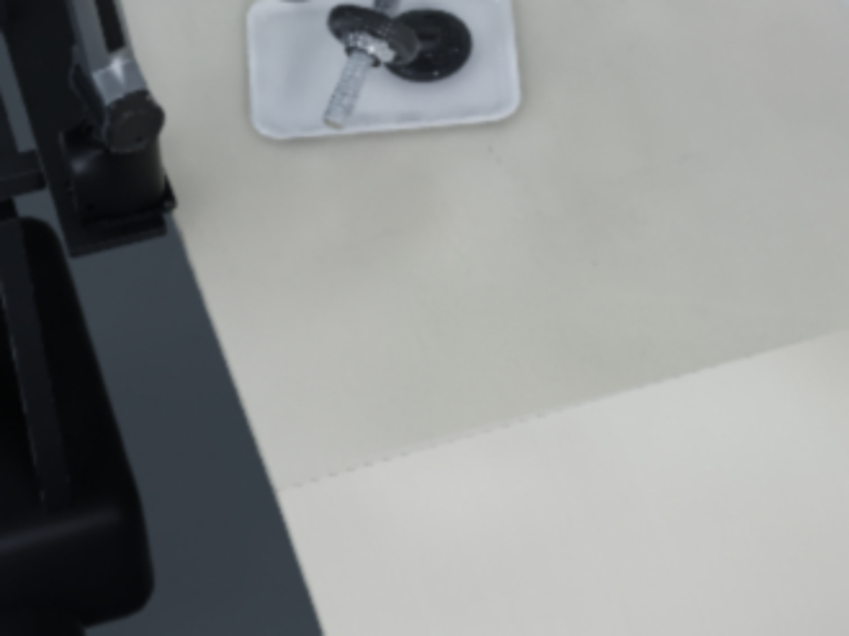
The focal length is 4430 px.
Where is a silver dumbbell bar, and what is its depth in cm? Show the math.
Location: (358, 68)
Edge pixels: (331, 128), (365, 52)
Apparent size = sqrt((365 - 331)^2 + (128 - 52)^2) = 83 px
Real size: about 8.1 cm
Depth = focal length * real size / apparent size = 4430 * 8.1 / 83 = 432.3 cm
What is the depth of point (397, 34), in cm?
426.2
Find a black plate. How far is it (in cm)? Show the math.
Location: (356, 14)
Edge pixels: (329, 14), (416, 51)
Apparent size = sqrt((416 - 329)^2 + (51 - 14)^2) = 95 px
Real size: about 9.1 cm
Depth = focal length * real size / apparent size = 4430 * 9.1 / 95 = 424.3 cm
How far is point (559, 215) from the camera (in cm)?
424.4
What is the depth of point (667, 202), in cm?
424.1
